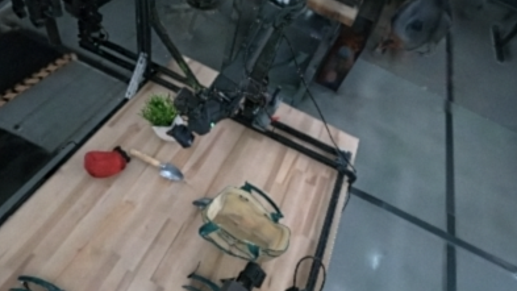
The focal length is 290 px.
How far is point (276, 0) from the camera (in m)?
0.690
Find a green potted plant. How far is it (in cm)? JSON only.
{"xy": [158, 107], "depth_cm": 81.4}
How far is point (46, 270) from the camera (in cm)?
64.4
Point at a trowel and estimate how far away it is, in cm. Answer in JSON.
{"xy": [172, 174], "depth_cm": 82.8}
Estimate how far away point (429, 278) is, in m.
1.842
